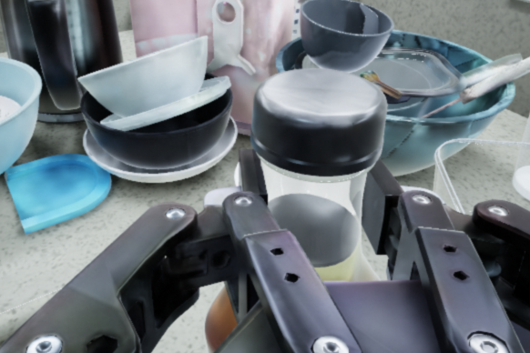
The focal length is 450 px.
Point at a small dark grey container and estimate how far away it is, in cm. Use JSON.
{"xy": [351, 26], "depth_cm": 57.3}
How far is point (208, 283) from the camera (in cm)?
12.3
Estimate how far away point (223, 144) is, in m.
0.548
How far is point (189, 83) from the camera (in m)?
0.480
